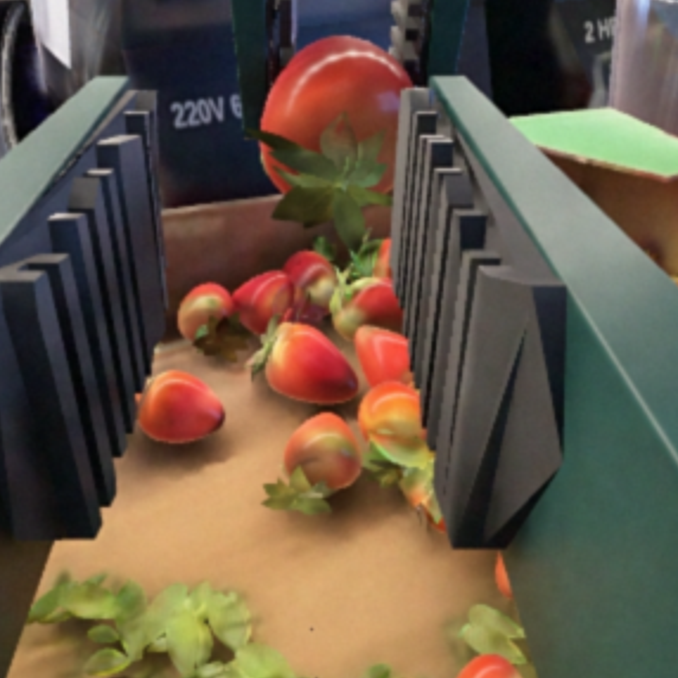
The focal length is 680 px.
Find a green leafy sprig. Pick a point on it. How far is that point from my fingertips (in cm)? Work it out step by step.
Where the fingertips would meet: pixel (281, 178), depth ≈ 8.2 cm
Green leafy sprig: pixel (181, 610), depth ≈ 16.9 cm
Forward = object depth − fingertip depth = 16.9 − 8.2 = 8.7 cm
Right of the fingertips ≈ -2.7 cm
Down from the fingertips ≈ 9.7 cm
Straight-line distance = √(forward² + right² + down²) = √(8.7² + (-2.7)² + 9.7²) = 13.3 cm
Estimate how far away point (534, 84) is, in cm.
38.2
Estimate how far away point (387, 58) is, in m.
0.10
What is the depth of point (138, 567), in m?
0.18
